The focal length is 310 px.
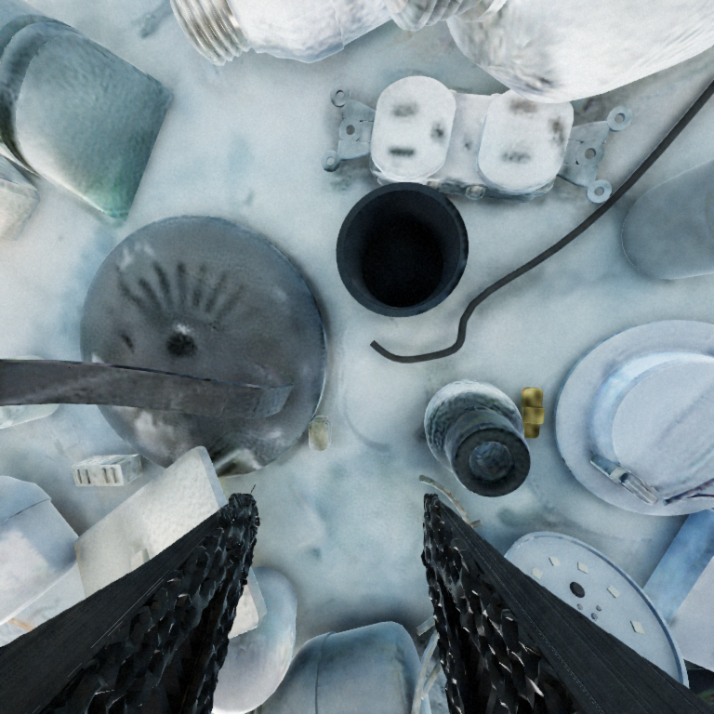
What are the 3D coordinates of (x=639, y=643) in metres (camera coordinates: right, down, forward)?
(0.092, 0.093, 0.101)

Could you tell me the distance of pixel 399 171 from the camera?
111 millimetres

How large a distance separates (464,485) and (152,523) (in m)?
0.14

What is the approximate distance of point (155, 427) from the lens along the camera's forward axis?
0.491 ft

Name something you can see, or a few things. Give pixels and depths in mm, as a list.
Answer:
- dark grey round disc (205, 353): 139 mm
- small yellowish block (320, 427): 138 mm
- black stepped cylinder (473, 413): 110 mm
- black socket cap (389, 265): 124 mm
- white double outlet (534, 144): 104 mm

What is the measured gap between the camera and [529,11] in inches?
2.57

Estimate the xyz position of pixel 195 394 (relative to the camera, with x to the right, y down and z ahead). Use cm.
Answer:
(-5.3, 1.2, 10.3)

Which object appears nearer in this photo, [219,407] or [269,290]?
[219,407]

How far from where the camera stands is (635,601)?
0.11 m

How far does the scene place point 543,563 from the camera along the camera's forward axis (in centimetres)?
11.9

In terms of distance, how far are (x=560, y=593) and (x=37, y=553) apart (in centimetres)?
23.1

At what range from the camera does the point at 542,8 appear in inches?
2.50

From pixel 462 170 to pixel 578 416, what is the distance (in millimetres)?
106

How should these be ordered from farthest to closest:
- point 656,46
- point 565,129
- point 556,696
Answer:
1. point 565,129
2. point 656,46
3. point 556,696

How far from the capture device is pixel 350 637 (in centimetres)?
14.2

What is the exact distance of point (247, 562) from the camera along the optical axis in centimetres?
8.6

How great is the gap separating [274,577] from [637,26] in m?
0.23

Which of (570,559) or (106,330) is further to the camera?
(106,330)
